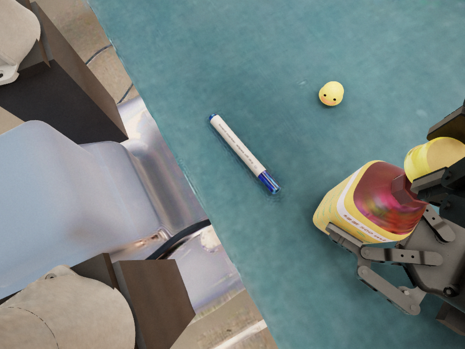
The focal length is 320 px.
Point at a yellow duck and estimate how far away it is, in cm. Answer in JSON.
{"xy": [333, 98], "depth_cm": 45.6}
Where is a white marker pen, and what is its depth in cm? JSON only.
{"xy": [226, 130], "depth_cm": 46.1}
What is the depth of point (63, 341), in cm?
27.5
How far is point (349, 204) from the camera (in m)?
0.283
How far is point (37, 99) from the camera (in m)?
0.614
